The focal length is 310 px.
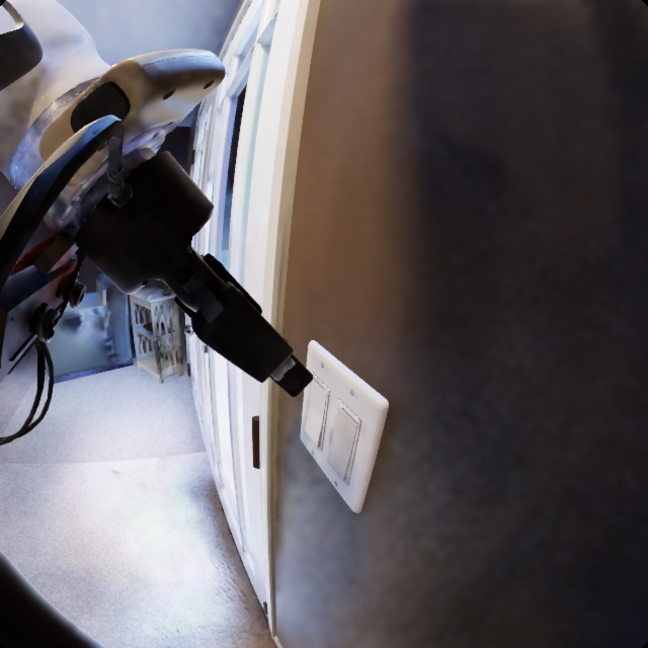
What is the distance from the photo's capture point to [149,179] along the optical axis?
122 mm

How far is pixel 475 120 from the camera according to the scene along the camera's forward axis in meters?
0.12

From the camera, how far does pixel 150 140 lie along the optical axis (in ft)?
0.42

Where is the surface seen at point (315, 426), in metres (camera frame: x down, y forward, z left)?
(0.092, 0.269, 0.008)

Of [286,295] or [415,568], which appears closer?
[415,568]

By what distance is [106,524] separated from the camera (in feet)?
3.35

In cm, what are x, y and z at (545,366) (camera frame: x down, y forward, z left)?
(1.7, 10.1, -8.7)

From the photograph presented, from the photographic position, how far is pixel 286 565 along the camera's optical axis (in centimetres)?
44.0

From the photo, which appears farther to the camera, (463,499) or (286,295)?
(286,295)

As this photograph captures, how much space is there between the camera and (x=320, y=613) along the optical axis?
0.32 metres

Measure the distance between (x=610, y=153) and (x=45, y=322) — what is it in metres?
0.25

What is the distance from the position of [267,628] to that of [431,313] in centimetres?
131.8

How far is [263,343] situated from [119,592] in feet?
4.75

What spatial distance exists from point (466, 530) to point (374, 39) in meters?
0.33

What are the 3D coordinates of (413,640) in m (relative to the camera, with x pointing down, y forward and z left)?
(0.261, 0.155, -0.074)

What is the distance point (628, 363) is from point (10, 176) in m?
0.28

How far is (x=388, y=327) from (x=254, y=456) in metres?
0.38

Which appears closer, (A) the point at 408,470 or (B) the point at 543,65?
(B) the point at 543,65

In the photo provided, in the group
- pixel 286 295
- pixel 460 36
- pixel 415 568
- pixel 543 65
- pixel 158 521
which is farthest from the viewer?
pixel 158 521

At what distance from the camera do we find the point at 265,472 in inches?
16.29

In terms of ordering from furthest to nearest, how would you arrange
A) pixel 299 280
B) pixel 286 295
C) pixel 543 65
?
pixel 286 295
pixel 299 280
pixel 543 65

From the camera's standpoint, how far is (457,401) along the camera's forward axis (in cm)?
14.3

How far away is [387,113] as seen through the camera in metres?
0.17
